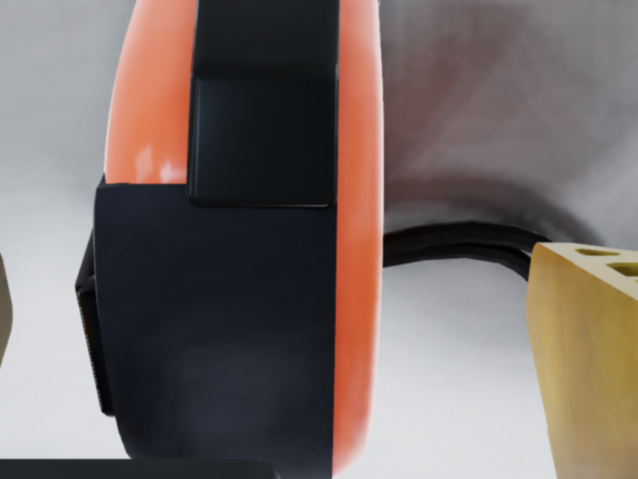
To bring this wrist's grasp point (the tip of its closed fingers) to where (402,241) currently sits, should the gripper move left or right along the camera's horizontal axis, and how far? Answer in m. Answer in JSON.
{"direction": "right", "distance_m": 0.025}

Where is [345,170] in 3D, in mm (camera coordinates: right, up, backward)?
(3, 8, -117)

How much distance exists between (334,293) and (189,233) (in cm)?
1.9

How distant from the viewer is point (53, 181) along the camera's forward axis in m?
0.200

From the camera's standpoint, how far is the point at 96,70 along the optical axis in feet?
0.602

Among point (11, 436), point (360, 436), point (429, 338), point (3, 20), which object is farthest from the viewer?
point (11, 436)

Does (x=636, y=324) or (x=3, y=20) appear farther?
(x=3, y=20)

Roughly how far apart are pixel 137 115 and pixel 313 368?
3.8 cm

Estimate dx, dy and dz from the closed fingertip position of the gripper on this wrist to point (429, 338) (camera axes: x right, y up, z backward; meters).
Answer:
(0.034, -0.016, -0.073)

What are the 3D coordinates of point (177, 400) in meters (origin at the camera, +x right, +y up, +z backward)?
(-0.018, -0.021, -0.124)

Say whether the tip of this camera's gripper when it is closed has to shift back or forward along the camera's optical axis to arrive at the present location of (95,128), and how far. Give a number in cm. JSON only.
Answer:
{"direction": "forward", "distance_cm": 3.7}

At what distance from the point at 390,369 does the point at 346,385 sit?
0.111 metres

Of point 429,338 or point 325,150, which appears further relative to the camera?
point 429,338

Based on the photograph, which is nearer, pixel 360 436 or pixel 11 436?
pixel 360 436

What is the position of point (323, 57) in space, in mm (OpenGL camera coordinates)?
(1, 22, -116)

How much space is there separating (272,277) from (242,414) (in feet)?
0.070

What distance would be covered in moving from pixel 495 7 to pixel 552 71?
18 millimetres

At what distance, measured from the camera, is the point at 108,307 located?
11.9 cm

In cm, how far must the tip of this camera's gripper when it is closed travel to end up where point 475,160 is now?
6.1

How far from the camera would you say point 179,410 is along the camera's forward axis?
125 mm

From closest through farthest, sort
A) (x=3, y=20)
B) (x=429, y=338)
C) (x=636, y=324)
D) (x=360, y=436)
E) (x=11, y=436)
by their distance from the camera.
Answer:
(x=636, y=324)
(x=360, y=436)
(x=3, y=20)
(x=429, y=338)
(x=11, y=436)

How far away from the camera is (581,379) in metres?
0.127

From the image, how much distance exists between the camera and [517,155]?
0.637 feet

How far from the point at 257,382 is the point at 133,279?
0.067 ft

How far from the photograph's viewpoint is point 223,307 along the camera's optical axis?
4.59 inches

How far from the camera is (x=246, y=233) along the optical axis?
0.115 m

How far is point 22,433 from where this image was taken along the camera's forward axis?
0.253 m
